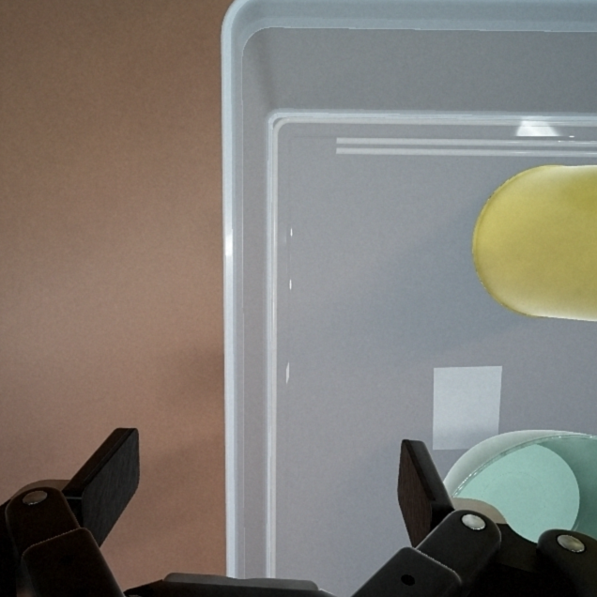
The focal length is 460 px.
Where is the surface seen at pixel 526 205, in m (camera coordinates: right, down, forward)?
(0.099, -0.041, 0.198)

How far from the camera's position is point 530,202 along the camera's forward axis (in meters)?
0.196

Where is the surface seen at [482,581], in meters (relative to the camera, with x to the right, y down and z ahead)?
(0.040, 0.061, 0.099)

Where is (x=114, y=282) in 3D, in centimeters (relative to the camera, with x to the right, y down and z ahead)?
(-9.8, -0.9, 24.1)

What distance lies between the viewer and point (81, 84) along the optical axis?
22.7 cm

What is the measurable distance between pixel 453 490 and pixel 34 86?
0.914 ft

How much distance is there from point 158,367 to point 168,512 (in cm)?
8.5

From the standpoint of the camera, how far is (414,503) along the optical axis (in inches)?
5.03

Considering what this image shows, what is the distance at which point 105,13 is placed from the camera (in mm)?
223

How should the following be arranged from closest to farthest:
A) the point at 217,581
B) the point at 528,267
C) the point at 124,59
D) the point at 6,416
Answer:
the point at 217,581, the point at 528,267, the point at 124,59, the point at 6,416

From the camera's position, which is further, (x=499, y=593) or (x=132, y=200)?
(x=132, y=200)

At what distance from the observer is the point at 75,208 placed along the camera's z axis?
23.6cm

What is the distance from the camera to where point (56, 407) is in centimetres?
25.0

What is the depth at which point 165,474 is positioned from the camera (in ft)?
0.838

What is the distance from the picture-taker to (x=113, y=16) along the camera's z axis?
223mm

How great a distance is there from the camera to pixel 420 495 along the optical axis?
12.1 centimetres

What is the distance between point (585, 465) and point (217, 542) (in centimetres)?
20.5

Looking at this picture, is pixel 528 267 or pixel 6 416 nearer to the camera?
pixel 528 267

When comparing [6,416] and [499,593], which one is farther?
[6,416]

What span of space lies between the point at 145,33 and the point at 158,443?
213 mm

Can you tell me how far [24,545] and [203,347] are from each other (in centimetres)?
15.7

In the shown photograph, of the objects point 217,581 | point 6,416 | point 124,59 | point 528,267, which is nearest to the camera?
point 217,581

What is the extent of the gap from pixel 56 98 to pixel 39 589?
0.227m
